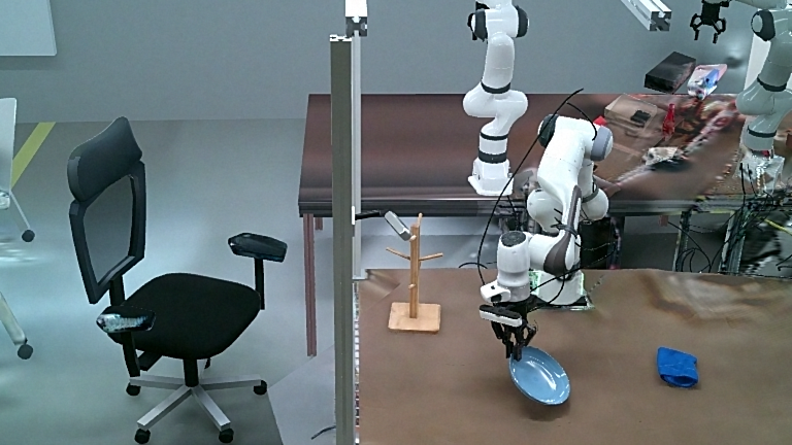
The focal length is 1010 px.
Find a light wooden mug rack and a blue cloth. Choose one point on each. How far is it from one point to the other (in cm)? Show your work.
Light wooden mug rack: at (423, 322), depth ~ 321.0 cm
Blue cloth: at (677, 367), depth ~ 298.3 cm
Offset in the image plane ~ 74.8 cm
Depth offset = 321.0 - 298.3 = 22.7 cm
Distance = sqrt(offset in the image plane**2 + depth offset**2) = sqrt(74.8**2 + 22.7**2) = 78.2 cm
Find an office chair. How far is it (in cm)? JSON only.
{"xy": [203, 323], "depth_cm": 372.4}
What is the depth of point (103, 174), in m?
3.607
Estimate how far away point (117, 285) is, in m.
3.906
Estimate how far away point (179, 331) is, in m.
3.682
